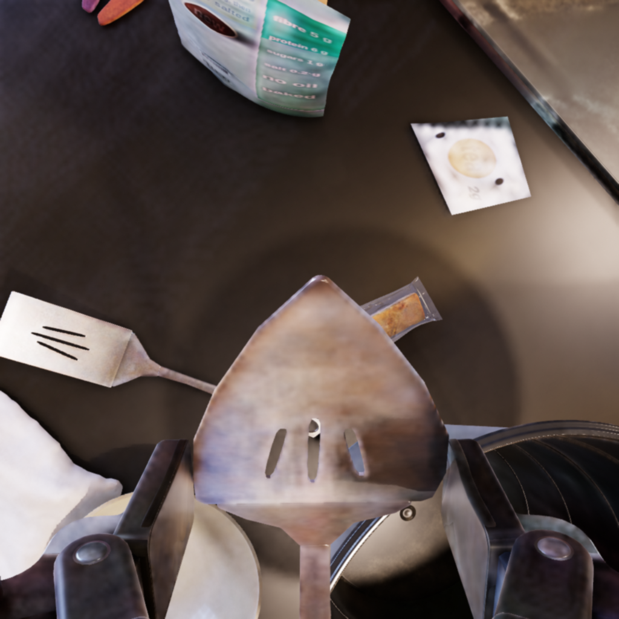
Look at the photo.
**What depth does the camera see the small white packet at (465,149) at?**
Somewhere near 22.5 inches.

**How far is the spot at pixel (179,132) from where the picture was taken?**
The depth is 21.4 inches.

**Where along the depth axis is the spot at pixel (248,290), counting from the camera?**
Estimated at 21.8 inches.

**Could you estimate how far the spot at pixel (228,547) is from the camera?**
Roughly 20.8 inches from the viewpoint.

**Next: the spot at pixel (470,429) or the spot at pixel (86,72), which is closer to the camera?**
Looks like the spot at pixel (470,429).

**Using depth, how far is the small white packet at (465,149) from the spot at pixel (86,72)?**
Best guess: 13.3 inches.

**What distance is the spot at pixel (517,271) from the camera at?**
Close to 23.0 inches.

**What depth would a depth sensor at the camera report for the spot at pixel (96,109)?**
About 21.0 inches from the camera.

